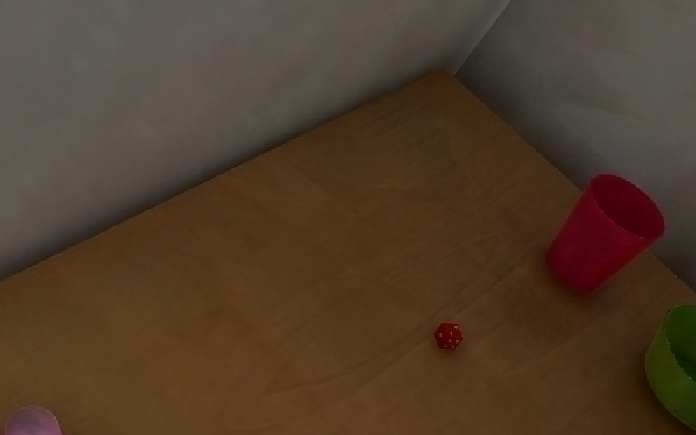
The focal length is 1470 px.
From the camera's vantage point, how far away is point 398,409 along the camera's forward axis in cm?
109.5

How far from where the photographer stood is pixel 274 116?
1.181 metres

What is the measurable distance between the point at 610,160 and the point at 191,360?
0.602 m

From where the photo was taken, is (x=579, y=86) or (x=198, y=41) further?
(x=579, y=86)

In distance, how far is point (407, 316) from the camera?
1177mm

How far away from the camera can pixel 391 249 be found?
4.032 feet

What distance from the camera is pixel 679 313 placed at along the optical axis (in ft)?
4.255

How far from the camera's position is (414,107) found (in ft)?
4.604

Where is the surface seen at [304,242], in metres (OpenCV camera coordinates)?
(-0.035, 0.020, 1.178)

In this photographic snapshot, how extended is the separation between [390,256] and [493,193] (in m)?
0.183

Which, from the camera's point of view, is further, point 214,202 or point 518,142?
point 518,142

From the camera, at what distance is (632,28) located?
1.415m

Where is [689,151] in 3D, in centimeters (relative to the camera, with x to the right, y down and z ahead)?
(32.4, -6.2, 142.4)

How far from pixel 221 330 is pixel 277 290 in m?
0.077

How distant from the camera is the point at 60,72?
81.5cm

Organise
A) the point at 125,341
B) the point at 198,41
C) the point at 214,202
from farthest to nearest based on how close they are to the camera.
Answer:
the point at 214,202
the point at 125,341
the point at 198,41

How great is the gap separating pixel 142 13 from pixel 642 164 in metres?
0.742
